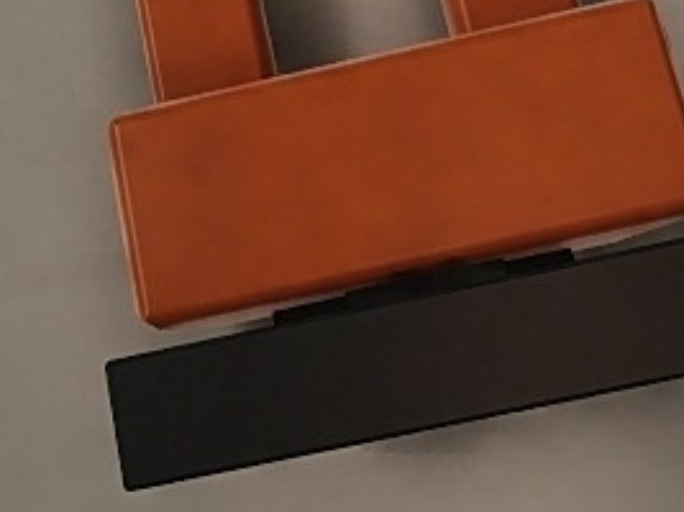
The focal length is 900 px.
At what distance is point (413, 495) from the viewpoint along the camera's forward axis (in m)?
0.121

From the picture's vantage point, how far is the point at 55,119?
12.7 centimetres

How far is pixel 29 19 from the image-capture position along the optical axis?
0.420 feet

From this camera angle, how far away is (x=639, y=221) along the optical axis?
3.35 inches

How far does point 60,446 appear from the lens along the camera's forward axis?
0.124 m

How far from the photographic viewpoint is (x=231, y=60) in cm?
11.2

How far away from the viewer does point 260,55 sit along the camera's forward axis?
11.3 centimetres

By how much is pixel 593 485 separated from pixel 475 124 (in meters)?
0.057

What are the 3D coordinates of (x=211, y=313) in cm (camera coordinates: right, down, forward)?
(-1.3, 0.5, 8.7)

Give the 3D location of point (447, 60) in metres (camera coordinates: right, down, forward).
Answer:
(0.010, -0.019, 0.085)

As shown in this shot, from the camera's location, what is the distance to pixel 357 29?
0.125 m
